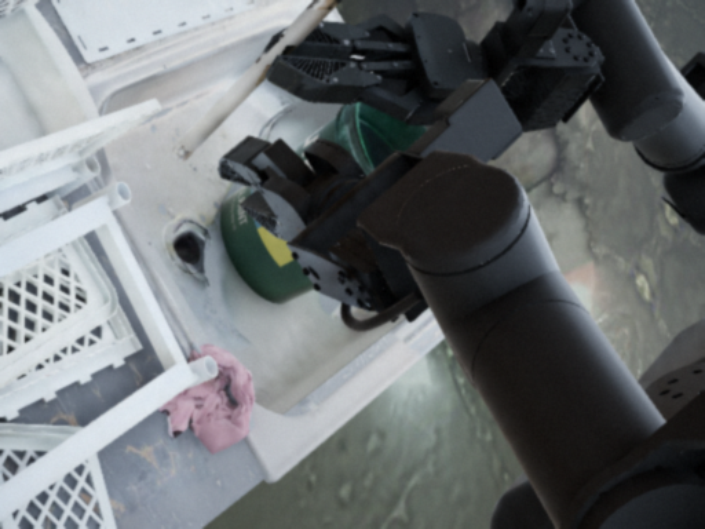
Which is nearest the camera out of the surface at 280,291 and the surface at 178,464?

surface at 178,464

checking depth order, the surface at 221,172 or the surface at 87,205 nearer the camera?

surface at 221,172

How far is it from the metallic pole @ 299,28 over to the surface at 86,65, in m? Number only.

0.41

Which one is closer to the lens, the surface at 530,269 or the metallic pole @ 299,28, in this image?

surface at 530,269

